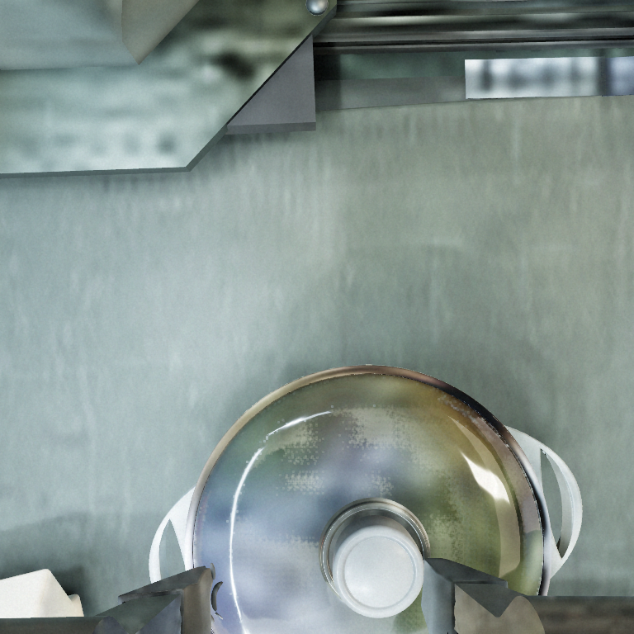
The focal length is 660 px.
Find the depth of point (120,267). (in centimeters) Format: JSON -> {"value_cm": 28.0}
Find the depth of point (385,360). (in centimeters) Format: JSON -> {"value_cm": 27.8}
Find the depth of point (355,409). (in centimeters) Format: JSON -> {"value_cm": 20.7}
Find the depth of point (385,144). (in centimeters) Format: JSON -> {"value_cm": 28.0}
